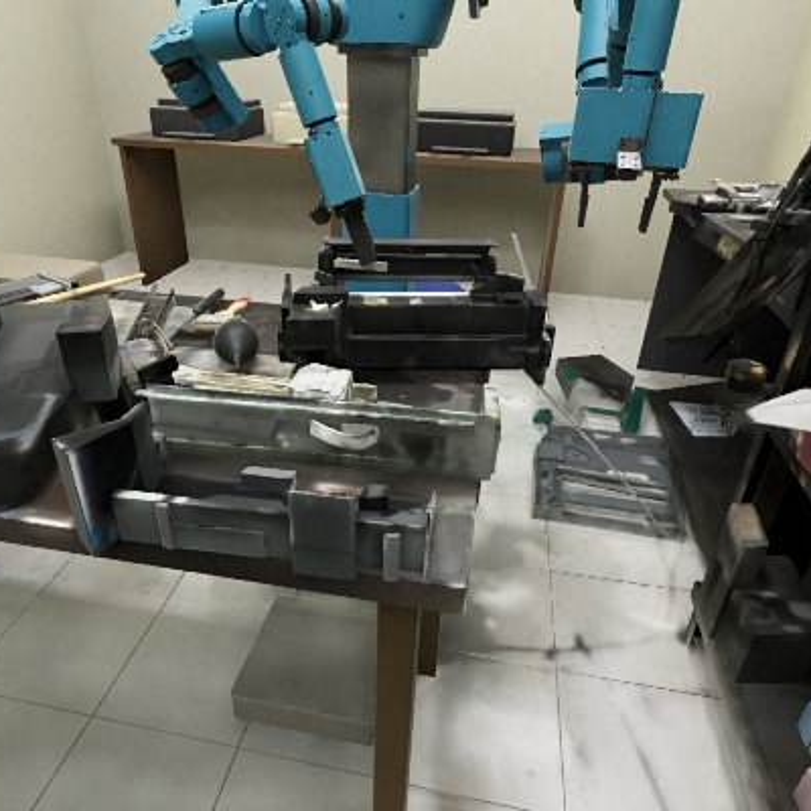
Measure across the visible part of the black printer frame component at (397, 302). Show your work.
True size ≈ 34.8 cm
Opposite edges: (281, 294), (549, 314)
Apparent size = √((549 - 281)² + (314 - 294)²) = 269 px
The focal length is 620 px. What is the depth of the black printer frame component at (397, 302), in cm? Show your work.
Distance from the camera = focal length × true size / apparent size = 620 × 34.8 / 269 = 80.2 cm
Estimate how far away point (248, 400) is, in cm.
61.4
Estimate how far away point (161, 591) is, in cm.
143.5
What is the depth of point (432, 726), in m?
1.167
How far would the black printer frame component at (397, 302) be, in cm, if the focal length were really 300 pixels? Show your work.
Distance from the camera = focal length × true size / apparent size = 300 × 34.8 / 269 = 38.8 cm
